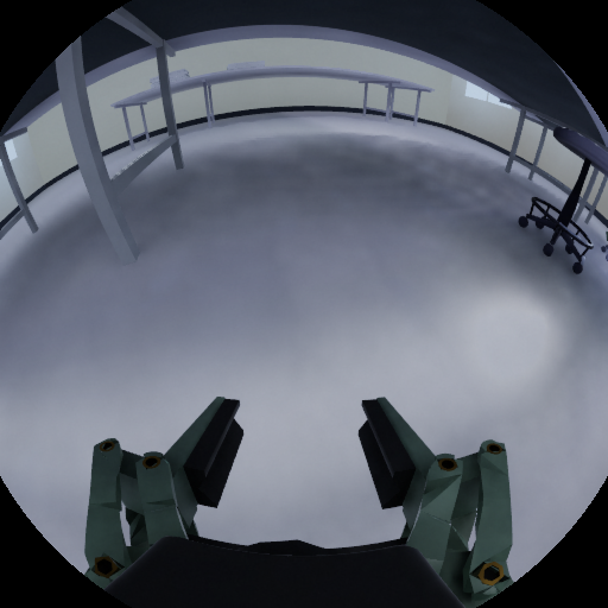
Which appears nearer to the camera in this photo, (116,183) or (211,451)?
(211,451)

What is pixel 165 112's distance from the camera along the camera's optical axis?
72.7 cm

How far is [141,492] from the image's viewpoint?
0.124 ft

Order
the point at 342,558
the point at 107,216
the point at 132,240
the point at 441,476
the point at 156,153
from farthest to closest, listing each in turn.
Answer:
the point at 156,153, the point at 132,240, the point at 107,216, the point at 441,476, the point at 342,558

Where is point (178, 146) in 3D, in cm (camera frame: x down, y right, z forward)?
(-76.1, -60.6, 88.0)

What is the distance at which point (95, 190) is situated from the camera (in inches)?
12.12

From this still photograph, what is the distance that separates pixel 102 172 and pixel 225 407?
511 mm

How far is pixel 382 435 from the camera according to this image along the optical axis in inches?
3.06

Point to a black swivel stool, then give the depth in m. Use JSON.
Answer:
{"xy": [548, 247], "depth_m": 0.483}

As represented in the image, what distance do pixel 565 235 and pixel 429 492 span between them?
3.457 feet

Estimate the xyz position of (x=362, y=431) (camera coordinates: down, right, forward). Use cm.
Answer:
(6.3, 2.9, 10.4)

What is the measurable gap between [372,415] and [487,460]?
0.174 feet

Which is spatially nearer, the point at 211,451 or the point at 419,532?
the point at 419,532

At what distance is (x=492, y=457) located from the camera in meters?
0.05

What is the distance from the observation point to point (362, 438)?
0.10 m

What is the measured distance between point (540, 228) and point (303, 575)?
1236 mm

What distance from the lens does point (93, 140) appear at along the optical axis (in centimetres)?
24.9

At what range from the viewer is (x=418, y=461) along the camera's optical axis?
5.9cm
